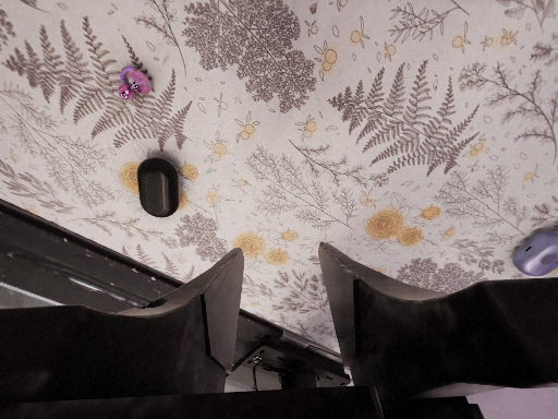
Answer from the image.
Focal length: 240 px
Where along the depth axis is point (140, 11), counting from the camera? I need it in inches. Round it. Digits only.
8
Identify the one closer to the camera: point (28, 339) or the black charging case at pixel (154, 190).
point (28, 339)
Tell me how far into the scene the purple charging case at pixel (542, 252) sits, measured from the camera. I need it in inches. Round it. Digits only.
12
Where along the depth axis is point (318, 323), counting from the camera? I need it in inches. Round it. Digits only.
16
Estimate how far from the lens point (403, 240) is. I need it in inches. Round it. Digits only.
12
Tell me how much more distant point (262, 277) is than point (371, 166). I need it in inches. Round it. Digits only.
3
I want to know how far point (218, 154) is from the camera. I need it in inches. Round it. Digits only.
10
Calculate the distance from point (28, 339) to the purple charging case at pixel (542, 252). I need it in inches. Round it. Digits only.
17
